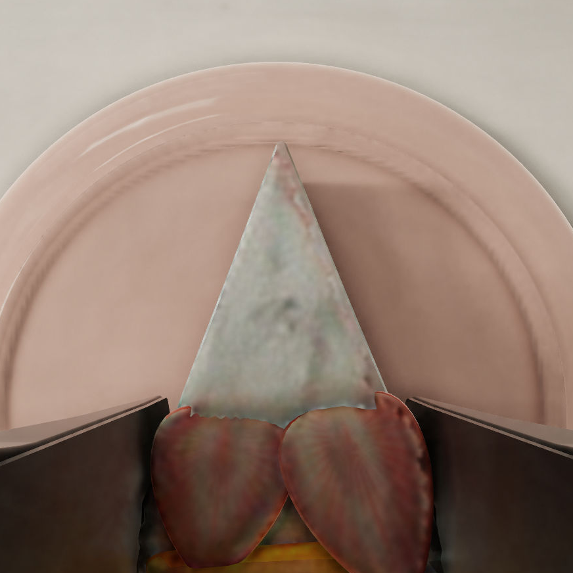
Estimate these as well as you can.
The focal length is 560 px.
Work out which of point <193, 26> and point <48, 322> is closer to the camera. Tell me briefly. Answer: Point <48, 322>, by the look of it.
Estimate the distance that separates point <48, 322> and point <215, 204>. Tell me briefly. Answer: Roughly 2.1 inches.
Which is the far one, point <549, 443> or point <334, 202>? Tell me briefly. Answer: Point <334, 202> is further away.
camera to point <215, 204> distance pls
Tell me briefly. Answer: 5.7 inches, roughly.
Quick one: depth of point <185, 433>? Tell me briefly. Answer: That's 3.8 inches.
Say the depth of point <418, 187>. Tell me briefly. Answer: It's about 5.7 inches away.
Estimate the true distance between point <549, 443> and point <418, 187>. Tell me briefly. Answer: Somewhere around 3.6 inches.
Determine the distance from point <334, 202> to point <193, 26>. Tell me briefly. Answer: It's about 3.1 inches.
